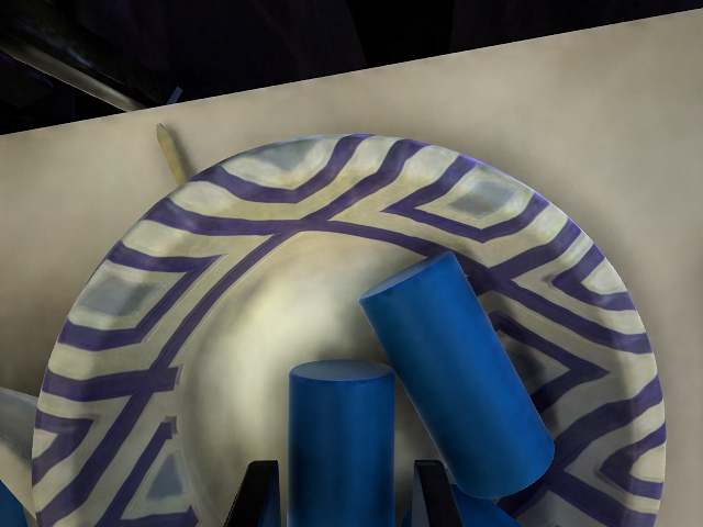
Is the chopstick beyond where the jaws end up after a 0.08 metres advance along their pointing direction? no
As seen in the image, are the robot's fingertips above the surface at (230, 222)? no
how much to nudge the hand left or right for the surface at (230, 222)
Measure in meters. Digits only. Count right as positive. -0.027
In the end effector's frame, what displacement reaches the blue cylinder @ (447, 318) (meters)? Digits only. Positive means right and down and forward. +0.025, -0.041, +0.007
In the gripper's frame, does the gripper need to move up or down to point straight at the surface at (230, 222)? up
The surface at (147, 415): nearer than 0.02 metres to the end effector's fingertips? no
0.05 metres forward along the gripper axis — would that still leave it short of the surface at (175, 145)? yes
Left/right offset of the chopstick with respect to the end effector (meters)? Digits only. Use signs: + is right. -0.061
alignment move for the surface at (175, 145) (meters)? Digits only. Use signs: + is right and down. -0.061, -0.087
